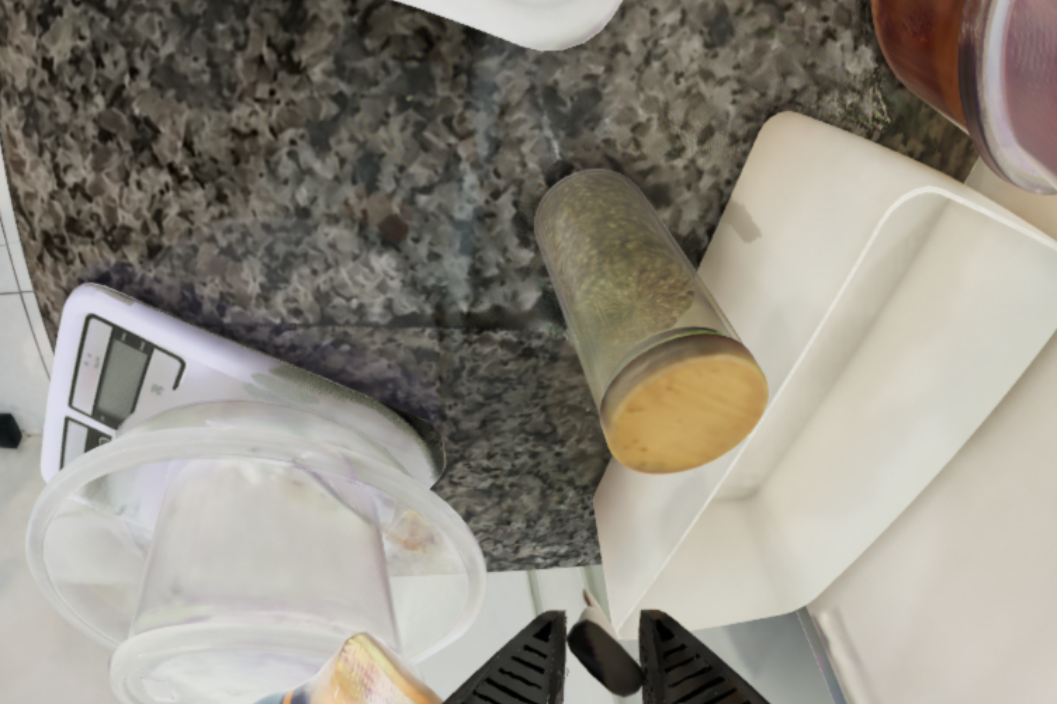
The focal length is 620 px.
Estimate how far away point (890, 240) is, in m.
0.323
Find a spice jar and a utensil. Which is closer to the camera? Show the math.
Spice jar: pixel (723, 402), depth ≈ 18.8 cm
Utensil: pixel (598, 658), depth ≈ 9.6 cm
Comparison: 9.6 < 18.8
Closer: utensil
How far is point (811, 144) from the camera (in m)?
0.220
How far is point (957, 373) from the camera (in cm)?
31.6
